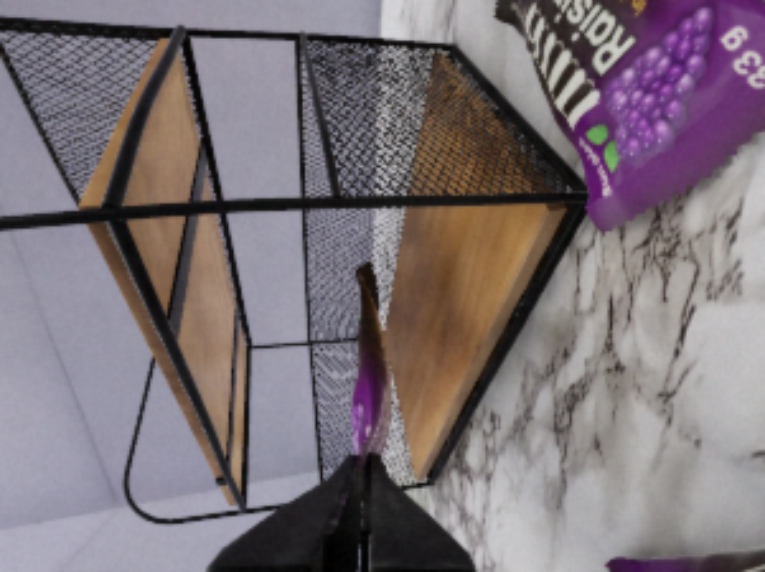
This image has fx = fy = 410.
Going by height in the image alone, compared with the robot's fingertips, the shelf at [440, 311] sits higher.
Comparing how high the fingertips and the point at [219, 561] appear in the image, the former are higher.
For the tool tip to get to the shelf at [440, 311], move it 4.4 centimetres to the right, 7.6 centimetres up and 10.4 centimetres forward.
